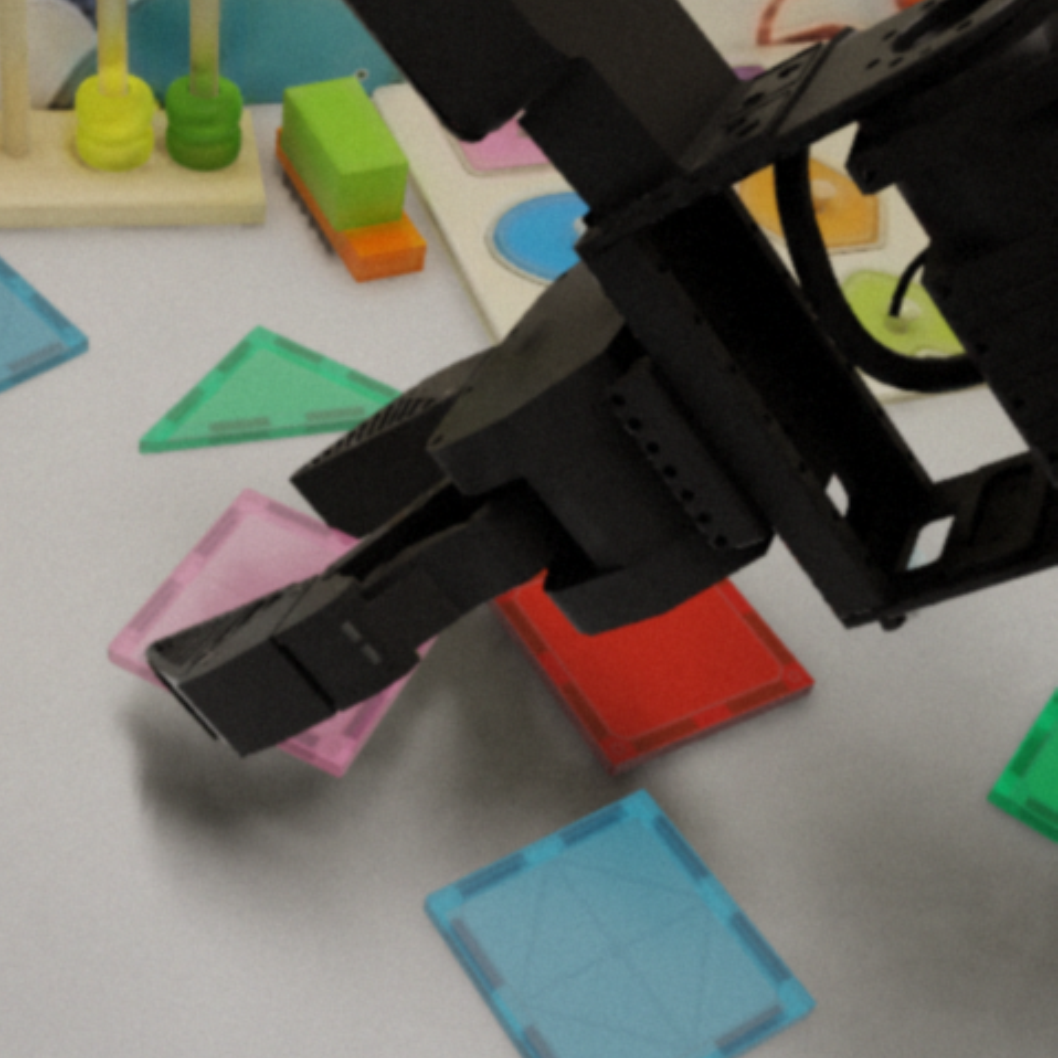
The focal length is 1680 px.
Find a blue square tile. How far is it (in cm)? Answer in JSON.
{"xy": [568, 955], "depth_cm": 43.9}
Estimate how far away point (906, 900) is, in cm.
46.7
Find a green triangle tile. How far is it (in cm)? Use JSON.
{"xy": [228, 409], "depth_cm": 57.1}
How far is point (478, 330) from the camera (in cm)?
61.9
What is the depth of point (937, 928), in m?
0.461
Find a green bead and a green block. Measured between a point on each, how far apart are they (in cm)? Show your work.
Green bead: at (221, 122), depth ≈ 63.6 cm
Green block: at (347, 180), depth ≈ 61.5 cm
Offset across the image ≈ 5.4 cm
Depth offset = 63.6 − 61.5 = 2.1 cm
Distance = √(offset across the image² + depth offset²) = √(5.4² + 2.1²) = 5.8 cm
